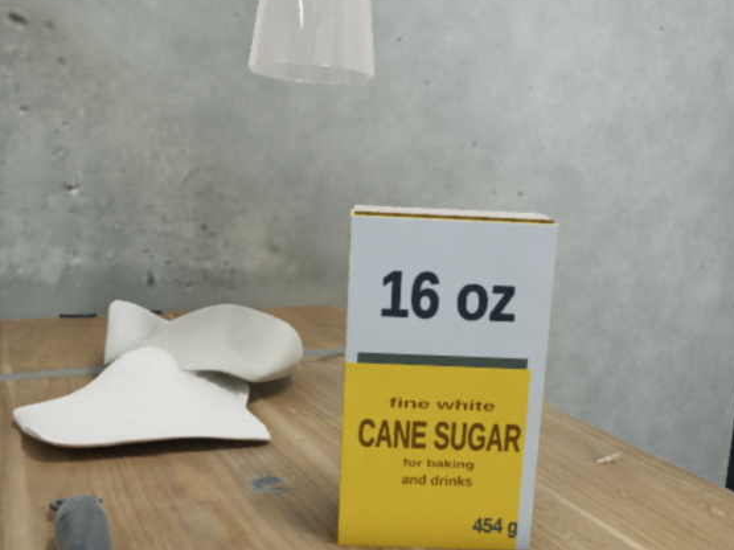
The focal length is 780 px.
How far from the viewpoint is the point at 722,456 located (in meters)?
1.389

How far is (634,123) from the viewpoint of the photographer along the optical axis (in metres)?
1.181

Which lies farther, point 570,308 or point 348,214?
point 570,308

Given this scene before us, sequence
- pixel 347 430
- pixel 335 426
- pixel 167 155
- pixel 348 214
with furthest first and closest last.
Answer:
pixel 348 214 → pixel 167 155 → pixel 335 426 → pixel 347 430

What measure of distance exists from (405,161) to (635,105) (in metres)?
0.396

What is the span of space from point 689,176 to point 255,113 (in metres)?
0.717

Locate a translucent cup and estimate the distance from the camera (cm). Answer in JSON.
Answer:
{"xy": [300, 41], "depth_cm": 49.3}

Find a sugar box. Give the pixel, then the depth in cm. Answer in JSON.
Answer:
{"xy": [479, 345], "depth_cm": 37.0}

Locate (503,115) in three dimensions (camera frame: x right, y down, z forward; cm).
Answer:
(18.7, -21.8, 108.0)

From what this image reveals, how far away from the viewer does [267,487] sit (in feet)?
1.475

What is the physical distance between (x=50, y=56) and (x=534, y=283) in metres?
0.661

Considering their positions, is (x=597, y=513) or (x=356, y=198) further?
(x=356, y=198)

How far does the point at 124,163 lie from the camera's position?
879 millimetres

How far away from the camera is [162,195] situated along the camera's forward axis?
2.957 feet

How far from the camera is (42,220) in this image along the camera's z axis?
0.852 m

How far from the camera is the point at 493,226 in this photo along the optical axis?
362 mm

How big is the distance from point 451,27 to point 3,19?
527 millimetres

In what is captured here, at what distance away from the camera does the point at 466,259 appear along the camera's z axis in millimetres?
364

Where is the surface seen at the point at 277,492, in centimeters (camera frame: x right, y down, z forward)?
(-5.1, 12.4, 44.3)
